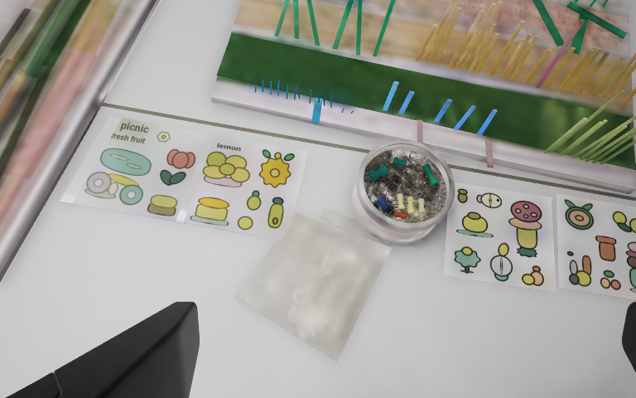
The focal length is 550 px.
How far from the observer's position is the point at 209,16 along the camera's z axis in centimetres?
42.0

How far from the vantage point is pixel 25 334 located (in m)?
0.319

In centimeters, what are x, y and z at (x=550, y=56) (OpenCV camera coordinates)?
(17.8, -10.9, 42.2)

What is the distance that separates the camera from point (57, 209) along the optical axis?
350 mm

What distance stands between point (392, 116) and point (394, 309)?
5.32 inches

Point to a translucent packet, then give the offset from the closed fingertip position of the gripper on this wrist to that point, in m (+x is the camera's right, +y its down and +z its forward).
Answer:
(341,264), offset (-0.004, 0.015, 0.233)

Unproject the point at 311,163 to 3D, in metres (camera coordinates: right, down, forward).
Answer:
(-0.004, -0.024, 0.378)

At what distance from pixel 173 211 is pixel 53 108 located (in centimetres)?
10.9

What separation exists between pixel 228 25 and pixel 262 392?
26.7 cm

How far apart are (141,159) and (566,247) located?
29.0 cm

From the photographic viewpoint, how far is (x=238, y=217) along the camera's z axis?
0.356 m

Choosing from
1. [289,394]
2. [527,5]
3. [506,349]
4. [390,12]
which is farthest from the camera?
[527,5]

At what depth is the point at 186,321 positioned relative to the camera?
0.101 m

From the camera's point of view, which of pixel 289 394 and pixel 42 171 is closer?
pixel 289 394

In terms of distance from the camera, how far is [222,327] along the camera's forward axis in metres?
0.330

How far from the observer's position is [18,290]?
328 millimetres

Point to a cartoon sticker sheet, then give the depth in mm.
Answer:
(175,185), 361 mm

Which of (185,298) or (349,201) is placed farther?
(349,201)

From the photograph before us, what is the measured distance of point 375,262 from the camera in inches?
13.77
